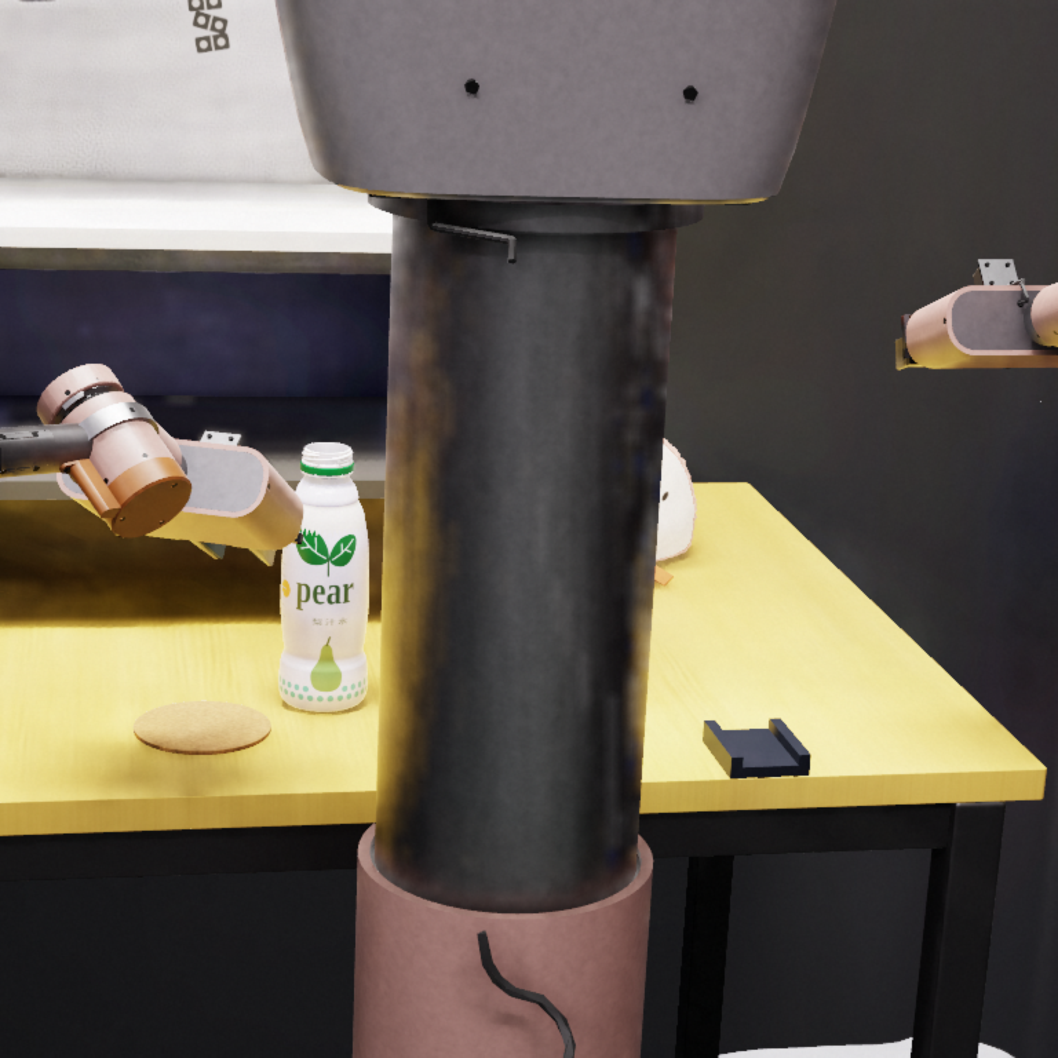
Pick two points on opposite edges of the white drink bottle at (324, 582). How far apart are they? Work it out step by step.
True size ≈ 20.4 cm
Edge pixels: (322, 711), (327, 442)
Apparent size = √((327 - 322)² + (711 - 442)²) = 269 px
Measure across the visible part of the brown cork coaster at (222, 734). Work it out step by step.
True size ≈ 10.0 cm
Edge pixels: (133, 728), (271, 728)
Apparent size = 271 - 133 = 138 px
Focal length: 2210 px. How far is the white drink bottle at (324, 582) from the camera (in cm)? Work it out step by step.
Depth = focal length · true size / apparent size = 2210 · 20.4 / 269 = 167.6 cm
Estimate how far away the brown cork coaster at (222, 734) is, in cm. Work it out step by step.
Depth = focal length · true size / apparent size = 2210 · 10.0 / 138 = 160.1 cm
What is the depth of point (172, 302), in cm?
206.5
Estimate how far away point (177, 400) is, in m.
2.08
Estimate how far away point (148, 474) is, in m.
1.27
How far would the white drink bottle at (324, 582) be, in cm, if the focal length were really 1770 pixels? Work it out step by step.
Depth = focal length · true size / apparent size = 1770 · 20.4 / 269 = 134.2 cm
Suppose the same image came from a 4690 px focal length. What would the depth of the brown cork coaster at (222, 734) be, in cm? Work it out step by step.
Depth = focal length · true size / apparent size = 4690 · 10.0 / 138 = 339.9 cm
